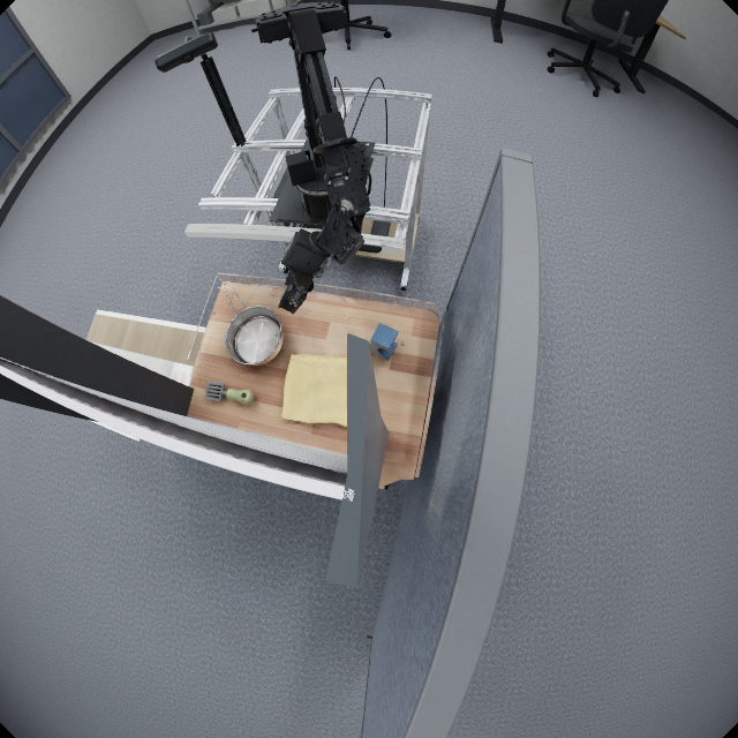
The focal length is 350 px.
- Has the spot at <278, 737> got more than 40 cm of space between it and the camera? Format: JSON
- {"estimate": true}
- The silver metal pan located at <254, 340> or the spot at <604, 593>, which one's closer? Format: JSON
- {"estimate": "silver metal pan located at <254, 340>"}
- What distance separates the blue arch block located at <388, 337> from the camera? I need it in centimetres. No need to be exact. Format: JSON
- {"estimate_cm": 49}
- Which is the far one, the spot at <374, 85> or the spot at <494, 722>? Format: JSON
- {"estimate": "spot at <374, 85>"}
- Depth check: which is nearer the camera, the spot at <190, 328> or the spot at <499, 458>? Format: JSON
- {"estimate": "spot at <499, 458>"}
